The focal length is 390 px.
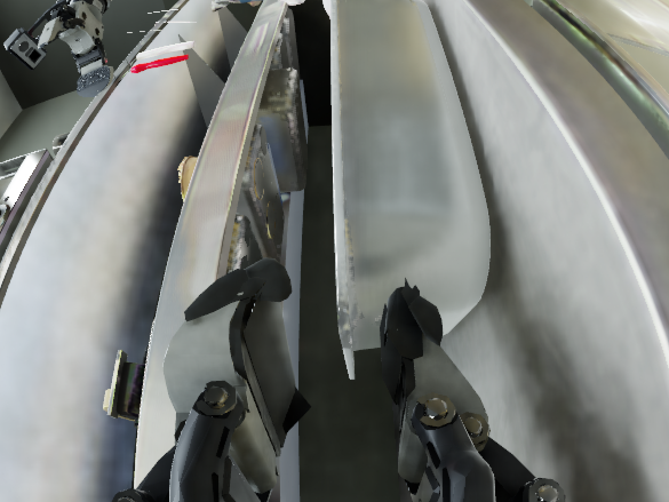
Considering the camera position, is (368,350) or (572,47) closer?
(572,47)

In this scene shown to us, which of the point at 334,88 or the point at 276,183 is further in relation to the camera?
the point at 276,183

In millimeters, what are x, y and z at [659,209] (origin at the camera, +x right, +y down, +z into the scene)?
(84, -13, 77)

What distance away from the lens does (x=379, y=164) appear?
158mm

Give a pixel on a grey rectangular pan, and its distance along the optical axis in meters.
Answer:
(387, 40), 0.195 meters

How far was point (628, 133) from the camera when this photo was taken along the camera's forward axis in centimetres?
9.6

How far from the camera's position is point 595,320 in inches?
3.35

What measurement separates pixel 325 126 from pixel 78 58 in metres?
0.822

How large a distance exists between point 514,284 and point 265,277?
0.098m

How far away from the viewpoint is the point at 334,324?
78.7cm

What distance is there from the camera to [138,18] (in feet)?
4.500

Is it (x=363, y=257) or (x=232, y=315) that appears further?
(x=363, y=257)

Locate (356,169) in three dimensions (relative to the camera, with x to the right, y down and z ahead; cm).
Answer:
(0.9, -3.3, 15.7)

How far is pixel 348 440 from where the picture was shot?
0.647 m

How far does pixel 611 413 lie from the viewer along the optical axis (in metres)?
0.074

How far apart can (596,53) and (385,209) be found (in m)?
0.138

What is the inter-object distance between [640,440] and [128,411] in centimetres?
35.5

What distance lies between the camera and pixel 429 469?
6.9 cm
